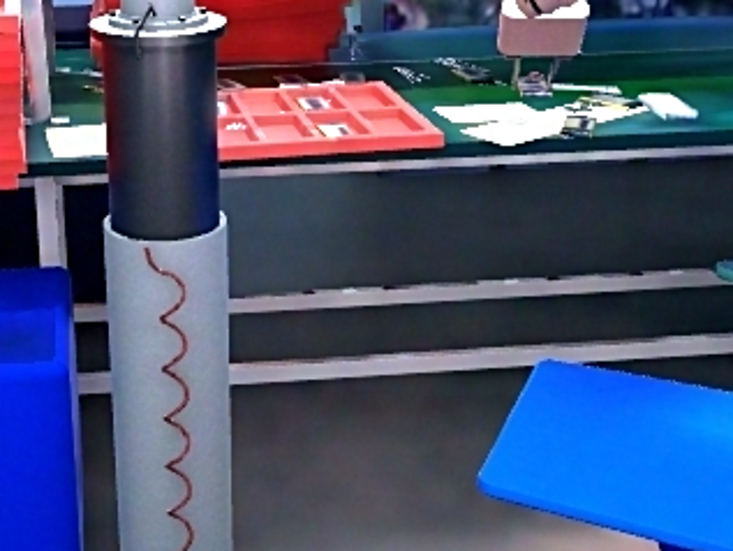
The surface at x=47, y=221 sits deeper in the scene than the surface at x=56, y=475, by 38 centimeters.
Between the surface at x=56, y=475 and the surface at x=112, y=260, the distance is 54 centimeters.
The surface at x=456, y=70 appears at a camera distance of 283 centimeters.
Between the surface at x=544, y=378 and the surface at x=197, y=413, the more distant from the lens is the surface at x=544, y=378.
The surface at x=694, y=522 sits 182 centimeters from the camera.
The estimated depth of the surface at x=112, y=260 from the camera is 174 centimeters.
